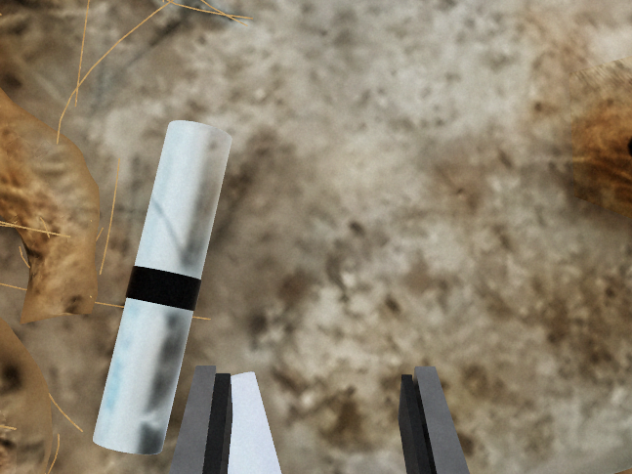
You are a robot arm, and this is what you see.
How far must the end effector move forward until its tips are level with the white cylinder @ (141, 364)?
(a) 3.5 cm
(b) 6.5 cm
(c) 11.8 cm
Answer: (a)
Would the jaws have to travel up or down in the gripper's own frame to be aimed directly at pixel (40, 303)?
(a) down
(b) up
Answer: (a)
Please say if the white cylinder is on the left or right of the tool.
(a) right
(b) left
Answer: (b)
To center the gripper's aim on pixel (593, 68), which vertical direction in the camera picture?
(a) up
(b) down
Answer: (a)
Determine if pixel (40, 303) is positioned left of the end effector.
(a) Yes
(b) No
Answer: (a)
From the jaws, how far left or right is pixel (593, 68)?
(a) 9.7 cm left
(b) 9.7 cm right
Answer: (b)
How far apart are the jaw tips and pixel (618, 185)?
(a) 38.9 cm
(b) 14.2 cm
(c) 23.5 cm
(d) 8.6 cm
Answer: (b)
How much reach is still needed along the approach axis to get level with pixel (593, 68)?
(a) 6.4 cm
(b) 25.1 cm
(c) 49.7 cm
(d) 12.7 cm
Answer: (d)
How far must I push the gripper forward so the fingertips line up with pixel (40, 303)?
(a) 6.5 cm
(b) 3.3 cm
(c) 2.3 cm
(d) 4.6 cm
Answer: (d)
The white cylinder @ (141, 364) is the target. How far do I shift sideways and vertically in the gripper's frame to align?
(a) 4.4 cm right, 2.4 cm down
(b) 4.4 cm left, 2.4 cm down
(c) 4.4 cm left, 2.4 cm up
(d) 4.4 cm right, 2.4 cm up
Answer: (b)
